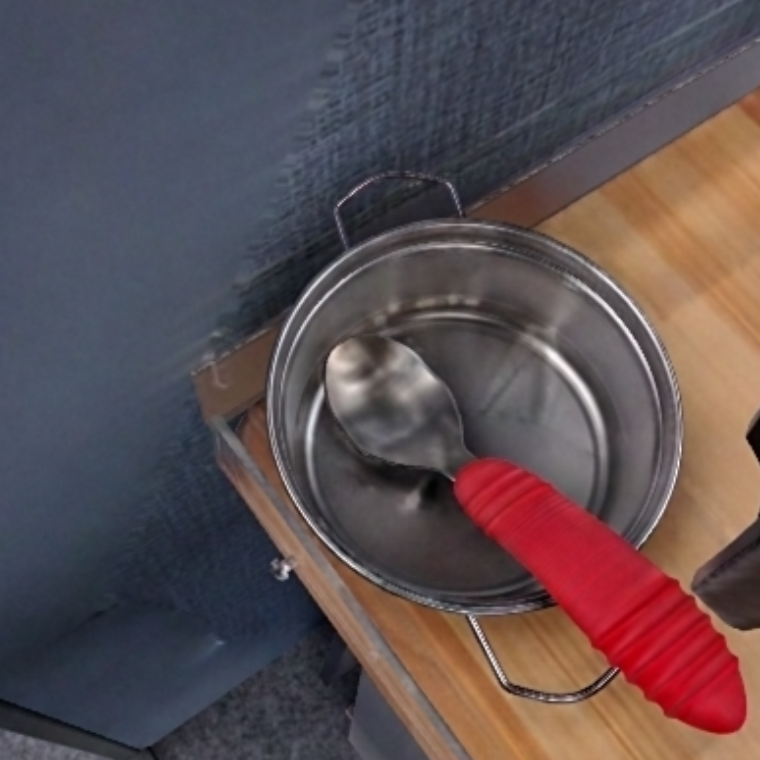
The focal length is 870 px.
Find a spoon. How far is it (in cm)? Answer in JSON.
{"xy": [605, 568], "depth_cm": 18.7}
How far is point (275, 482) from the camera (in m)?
0.236
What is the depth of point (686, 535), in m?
0.235
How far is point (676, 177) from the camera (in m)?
0.276
